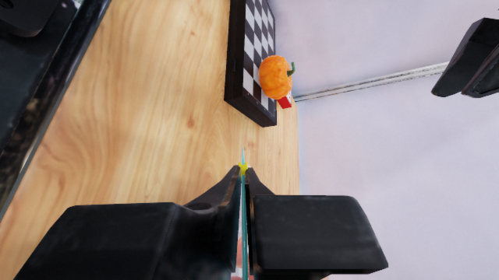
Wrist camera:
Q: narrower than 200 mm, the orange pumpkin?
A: Yes
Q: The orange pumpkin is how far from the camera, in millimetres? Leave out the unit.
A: 317
